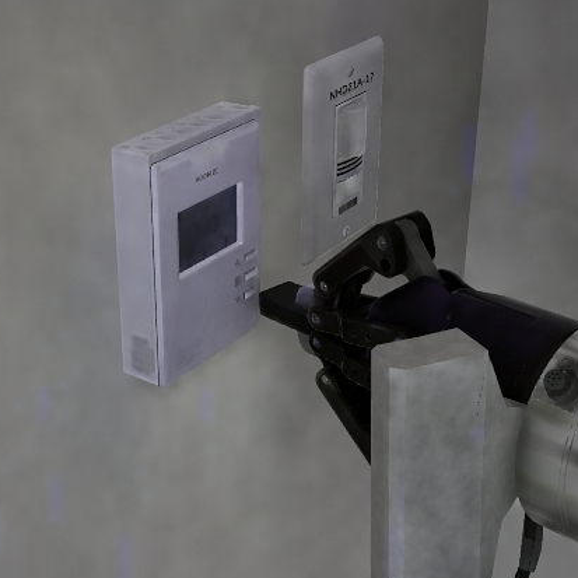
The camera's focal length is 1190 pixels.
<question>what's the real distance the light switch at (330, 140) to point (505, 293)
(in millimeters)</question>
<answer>265</answer>
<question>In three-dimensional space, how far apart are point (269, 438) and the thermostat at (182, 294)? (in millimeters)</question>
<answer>184</answer>
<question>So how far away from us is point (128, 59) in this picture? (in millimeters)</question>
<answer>512</answer>
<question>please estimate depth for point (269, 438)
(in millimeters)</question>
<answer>707</answer>
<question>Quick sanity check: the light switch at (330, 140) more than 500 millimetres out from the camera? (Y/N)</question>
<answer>Y</answer>
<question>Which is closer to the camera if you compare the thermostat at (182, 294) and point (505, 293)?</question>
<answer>thermostat at (182, 294)</answer>
